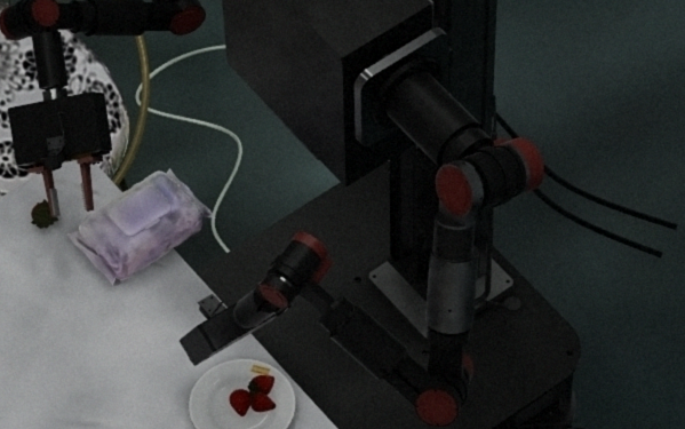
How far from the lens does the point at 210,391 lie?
4.204m

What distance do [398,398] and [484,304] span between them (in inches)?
9.07

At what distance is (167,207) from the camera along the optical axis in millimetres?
4335

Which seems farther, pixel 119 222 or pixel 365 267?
pixel 365 267

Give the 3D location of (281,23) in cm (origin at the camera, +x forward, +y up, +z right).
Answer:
(399.2, 26.7, -8.5)

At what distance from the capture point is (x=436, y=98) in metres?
3.900

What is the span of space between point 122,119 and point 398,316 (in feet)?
1.893

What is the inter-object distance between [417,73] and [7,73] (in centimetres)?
116.2

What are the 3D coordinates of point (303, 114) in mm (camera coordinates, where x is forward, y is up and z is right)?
(4107, 143, -56)

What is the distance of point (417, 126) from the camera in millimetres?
3897

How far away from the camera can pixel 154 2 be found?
441.4 centimetres

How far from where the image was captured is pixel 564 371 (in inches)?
186.54

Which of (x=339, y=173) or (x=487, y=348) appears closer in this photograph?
(x=339, y=173)

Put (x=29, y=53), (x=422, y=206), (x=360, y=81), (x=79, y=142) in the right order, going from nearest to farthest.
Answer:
(x=360, y=81) < (x=79, y=142) < (x=422, y=206) < (x=29, y=53)

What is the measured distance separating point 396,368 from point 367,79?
1.319ft

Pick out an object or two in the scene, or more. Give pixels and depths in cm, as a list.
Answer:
- white plate [206,412]: 418.3 cm

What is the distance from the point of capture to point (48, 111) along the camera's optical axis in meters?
4.238

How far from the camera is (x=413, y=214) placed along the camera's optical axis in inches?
186.11
